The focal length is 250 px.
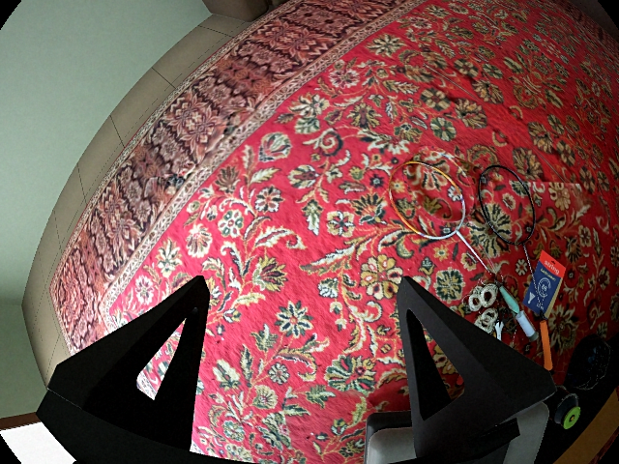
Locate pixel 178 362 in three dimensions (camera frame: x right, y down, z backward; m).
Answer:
(-0.055, 0.055, -0.087)

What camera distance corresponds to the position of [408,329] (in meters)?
0.096

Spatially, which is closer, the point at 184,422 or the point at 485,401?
the point at 485,401

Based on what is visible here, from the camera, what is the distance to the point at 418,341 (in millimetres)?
93

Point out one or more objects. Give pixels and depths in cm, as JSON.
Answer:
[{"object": "white string coils", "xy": [494, 315], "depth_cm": 53.3}, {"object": "blue string packet", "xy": [547, 277], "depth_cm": 51.8}]

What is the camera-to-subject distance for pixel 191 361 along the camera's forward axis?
89 mm

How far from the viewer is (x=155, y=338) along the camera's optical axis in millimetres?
66

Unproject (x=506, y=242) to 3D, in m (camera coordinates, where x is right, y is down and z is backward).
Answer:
(0.555, 0.029, -0.569)

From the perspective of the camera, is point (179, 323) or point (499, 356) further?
point (179, 323)

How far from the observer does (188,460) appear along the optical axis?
0.029 m

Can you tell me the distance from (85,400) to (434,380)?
11.6 cm

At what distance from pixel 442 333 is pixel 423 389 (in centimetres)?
3.3

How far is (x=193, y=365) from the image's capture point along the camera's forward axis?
9.0 centimetres

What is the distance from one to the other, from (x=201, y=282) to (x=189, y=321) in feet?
0.060

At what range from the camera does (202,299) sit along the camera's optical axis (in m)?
0.105

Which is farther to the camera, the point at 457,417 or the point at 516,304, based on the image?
the point at 516,304

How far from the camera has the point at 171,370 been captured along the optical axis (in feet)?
0.278

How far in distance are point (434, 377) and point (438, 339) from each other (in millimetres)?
28
